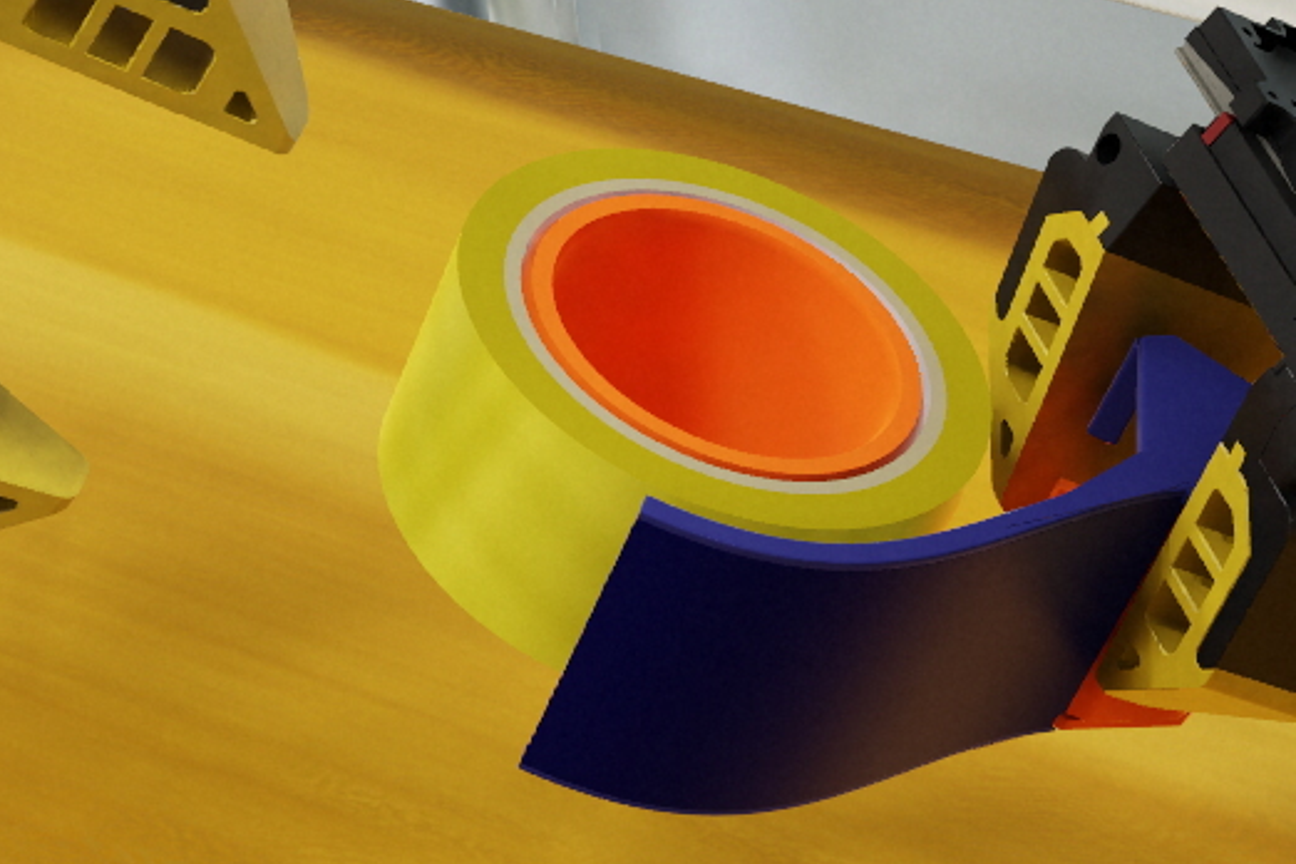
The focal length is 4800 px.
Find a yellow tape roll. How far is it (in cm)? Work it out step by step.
Position in the image: (527, 557)
Edge pixels: (380, 479), (922, 278)
Size in the image = √((922 − 380)² + (479 − 278)²) = 578 px
Actual size ≈ 10.6 cm
Distance = focal length × actual size / size in the image = 4800 × 10.6 / 578 = 88.0 cm
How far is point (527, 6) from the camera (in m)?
1.956
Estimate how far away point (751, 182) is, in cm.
87.3
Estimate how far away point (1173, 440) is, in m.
0.834
